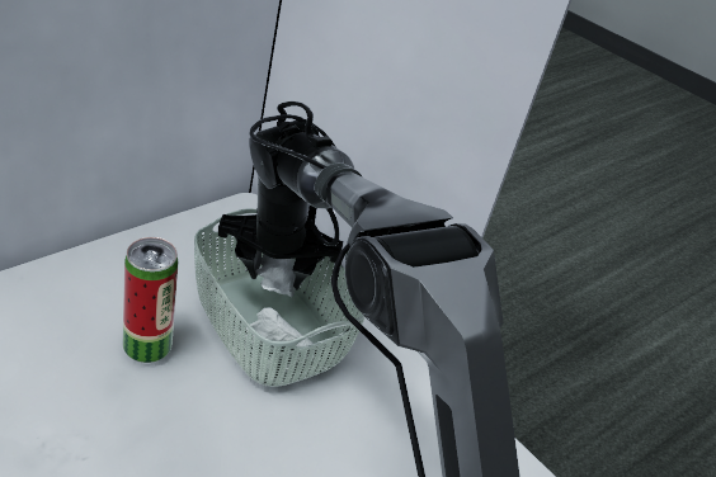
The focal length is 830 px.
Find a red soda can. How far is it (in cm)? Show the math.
Location: (154, 300)
Edges: (123, 299), (174, 301)
Apparent size = √((174 − 123)² + (301 − 299)²) = 51 px
True size ≈ 5.6 cm
Distance from the camera = focal length × true size / apparent size = 830 × 5.6 / 51 = 91.1 cm
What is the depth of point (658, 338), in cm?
219.1
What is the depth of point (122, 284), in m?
1.049
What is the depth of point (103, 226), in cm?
110.9
